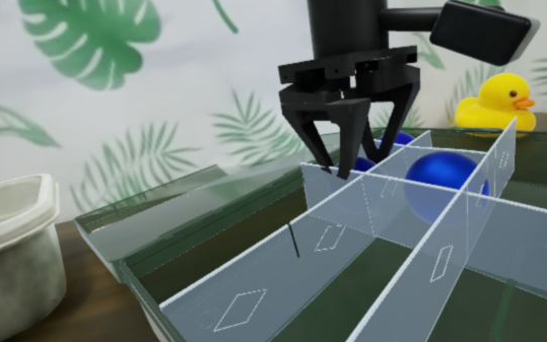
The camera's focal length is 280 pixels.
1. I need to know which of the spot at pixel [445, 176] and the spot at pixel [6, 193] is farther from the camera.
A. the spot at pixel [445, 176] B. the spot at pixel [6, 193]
B
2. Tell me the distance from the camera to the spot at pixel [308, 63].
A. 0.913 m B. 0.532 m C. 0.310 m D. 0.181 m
D
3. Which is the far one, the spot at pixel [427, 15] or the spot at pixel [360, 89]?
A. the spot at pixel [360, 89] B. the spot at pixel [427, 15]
A
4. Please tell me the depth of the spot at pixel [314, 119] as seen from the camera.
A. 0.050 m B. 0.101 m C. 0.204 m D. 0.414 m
C
